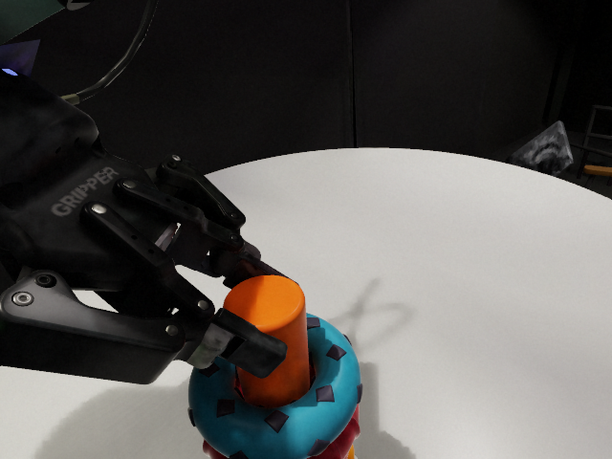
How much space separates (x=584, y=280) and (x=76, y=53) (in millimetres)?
1485

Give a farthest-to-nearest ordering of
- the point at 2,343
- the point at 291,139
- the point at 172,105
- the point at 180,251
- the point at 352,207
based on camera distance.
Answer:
1. the point at 291,139
2. the point at 172,105
3. the point at 352,207
4. the point at 180,251
5. the point at 2,343

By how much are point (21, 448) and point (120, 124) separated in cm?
129.9

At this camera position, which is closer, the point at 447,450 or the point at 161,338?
the point at 161,338

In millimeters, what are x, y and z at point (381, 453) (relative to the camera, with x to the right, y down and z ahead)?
(62, 184, 325)

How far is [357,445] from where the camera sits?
1.091 feet

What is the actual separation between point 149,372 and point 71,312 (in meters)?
0.037

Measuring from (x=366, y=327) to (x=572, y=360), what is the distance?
0.202 meters

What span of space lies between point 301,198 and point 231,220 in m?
0.528

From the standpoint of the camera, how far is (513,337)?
41.9cm

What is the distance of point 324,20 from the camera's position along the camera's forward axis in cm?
181.8

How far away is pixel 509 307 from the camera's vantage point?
45.7 cm

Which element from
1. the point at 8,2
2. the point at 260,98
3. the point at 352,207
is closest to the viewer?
the point at 8,2

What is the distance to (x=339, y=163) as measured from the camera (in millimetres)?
873

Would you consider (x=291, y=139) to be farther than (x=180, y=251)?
Yes

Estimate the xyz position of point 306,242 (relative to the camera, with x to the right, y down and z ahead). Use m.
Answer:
(0.001, 0.020, 0.609)

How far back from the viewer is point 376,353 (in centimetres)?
41.4

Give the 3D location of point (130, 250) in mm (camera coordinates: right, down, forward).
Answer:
(-69, 8, 156)

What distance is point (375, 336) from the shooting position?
1.427 feet

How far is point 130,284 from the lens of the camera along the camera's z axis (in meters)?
0.169

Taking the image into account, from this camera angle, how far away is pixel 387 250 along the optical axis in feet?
1.885

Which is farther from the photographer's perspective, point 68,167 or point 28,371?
point 28,371

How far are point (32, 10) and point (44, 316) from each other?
0.130m
